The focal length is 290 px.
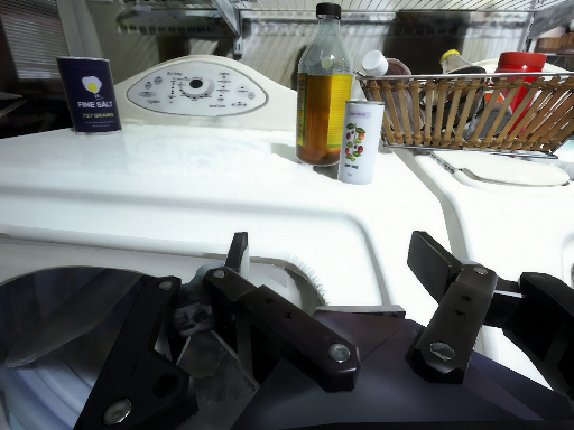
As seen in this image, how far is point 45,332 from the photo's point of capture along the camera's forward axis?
573 mm

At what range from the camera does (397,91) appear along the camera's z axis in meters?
0.41

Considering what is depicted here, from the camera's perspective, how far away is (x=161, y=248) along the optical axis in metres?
0.29

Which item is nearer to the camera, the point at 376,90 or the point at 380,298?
the point at 380,298

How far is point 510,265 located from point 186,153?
1.376 feet

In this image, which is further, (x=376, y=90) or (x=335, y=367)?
(x=376, y=90)

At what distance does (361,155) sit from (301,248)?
121 millimetres

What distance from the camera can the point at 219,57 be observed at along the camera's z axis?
28.17 inches

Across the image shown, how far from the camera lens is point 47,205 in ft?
1.06

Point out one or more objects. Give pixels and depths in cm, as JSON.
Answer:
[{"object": "small can", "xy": [359, 169], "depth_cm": 31.9}, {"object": "white cap brown bottle", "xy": [392, 69], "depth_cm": 41.0}, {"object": "wicker wire basket", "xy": [497, 141], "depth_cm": 41.1}, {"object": "dark blue canister", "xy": [93, 117], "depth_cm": 56.0}, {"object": "amber liquid bottle", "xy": [329, 48], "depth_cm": 34.5}]

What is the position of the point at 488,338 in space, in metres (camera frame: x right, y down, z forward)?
(0.144, 0.089, 0.210)

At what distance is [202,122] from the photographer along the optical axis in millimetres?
710

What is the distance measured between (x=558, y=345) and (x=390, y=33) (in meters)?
1.02

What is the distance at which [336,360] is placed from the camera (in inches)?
2.74

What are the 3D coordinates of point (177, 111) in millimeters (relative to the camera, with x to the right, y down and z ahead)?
(-267, -254, 716)

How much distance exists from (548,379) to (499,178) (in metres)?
0.28

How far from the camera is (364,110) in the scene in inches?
11.57

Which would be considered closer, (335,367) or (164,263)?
(335,367)
